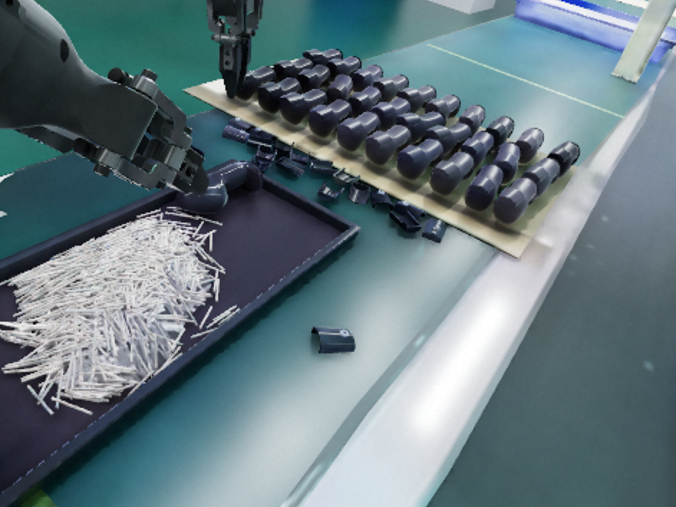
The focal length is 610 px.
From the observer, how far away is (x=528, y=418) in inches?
18.22

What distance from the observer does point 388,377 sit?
447 millimetres

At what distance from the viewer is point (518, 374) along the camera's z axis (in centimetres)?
49.9

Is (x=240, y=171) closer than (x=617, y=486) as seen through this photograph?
No

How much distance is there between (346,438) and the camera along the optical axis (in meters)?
0.39

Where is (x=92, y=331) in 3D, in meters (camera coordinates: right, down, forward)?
(-0.158, 0.049, 0.379)

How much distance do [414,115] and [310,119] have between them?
5.50 inches

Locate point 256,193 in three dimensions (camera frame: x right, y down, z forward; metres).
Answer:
(-0.083, -0.061, 0.592)

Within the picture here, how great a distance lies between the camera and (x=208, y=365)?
0.40 metres

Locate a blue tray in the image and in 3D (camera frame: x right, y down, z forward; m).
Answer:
(546, 13), at (0.570, -0.679, 1.743)

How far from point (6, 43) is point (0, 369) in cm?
24.1

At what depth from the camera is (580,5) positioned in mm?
1941

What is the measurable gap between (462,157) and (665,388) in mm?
298

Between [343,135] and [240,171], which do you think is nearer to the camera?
[240,171]

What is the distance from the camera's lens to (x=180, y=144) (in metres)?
0.26

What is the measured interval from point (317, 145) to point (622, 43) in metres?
1.32

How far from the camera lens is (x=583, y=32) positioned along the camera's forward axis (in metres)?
1.72

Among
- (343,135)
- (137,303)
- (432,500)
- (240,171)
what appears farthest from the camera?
(343,135)
